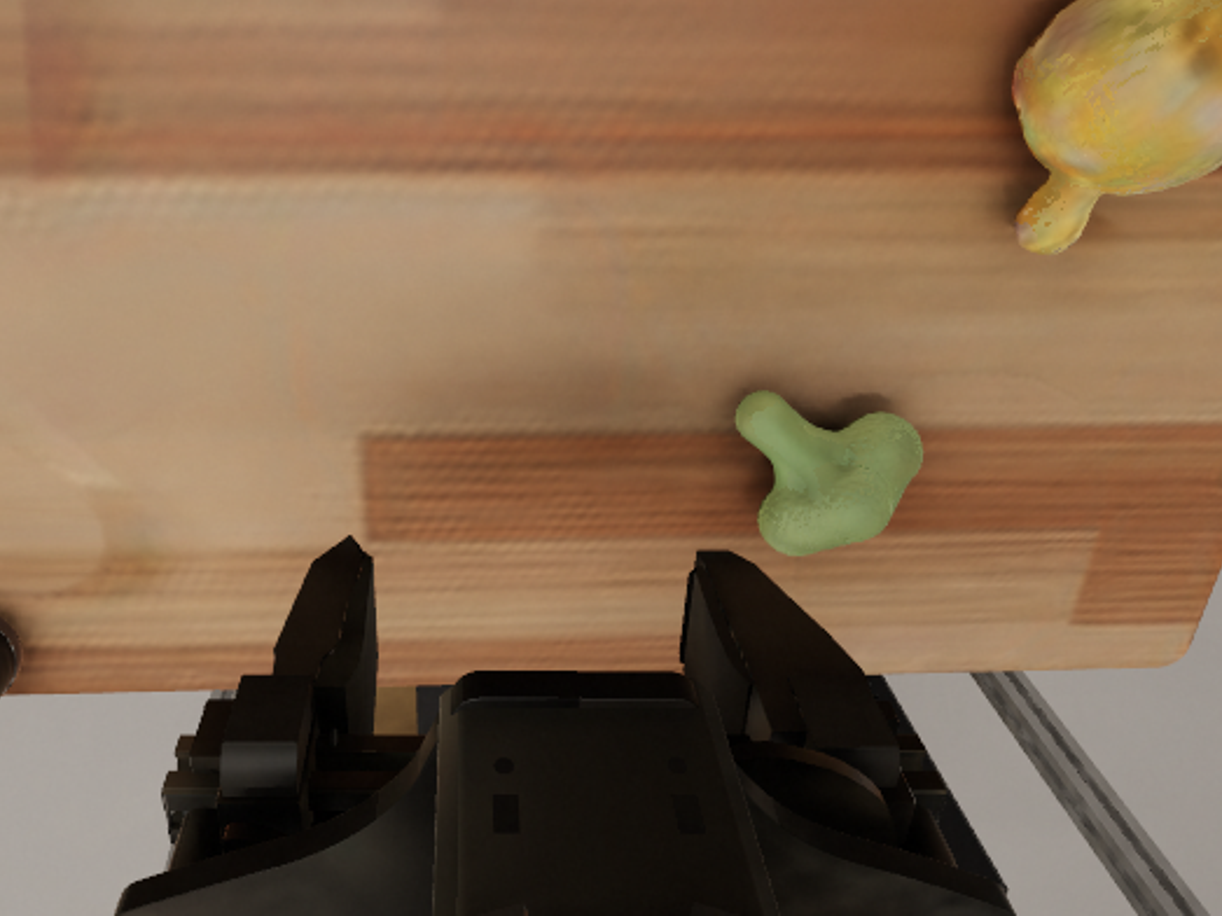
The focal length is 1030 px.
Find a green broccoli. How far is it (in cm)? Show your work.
Location: (835, 468)
Endpoints: (775, 474), (920, 442)
Span in pixels = √((920 - 775)² + (474 - 442)²) = 148 px
Physical span ≈ 3.1 cm
Distance = focal length · physical span / span in pixels = 1030 · 3.1 / 148 = 21.6 cm
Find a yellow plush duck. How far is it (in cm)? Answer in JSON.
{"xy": [1181, 110], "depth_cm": 17.5}
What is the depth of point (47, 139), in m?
0.208
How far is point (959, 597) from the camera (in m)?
0.269
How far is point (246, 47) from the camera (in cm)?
20.1
